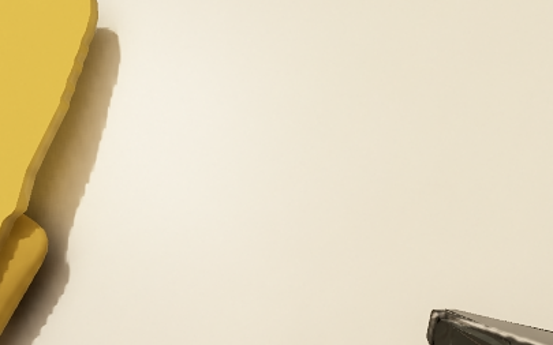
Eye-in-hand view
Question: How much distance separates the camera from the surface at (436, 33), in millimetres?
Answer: 218 millimetres.

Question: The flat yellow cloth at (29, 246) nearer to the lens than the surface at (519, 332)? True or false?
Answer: False.

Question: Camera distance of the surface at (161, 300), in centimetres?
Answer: 19.6 centimetres.

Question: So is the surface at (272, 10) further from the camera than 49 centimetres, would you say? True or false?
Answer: False.

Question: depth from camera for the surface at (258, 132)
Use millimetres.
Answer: 214 millimetres.

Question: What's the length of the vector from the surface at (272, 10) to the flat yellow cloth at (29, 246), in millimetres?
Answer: 107 millimetres.

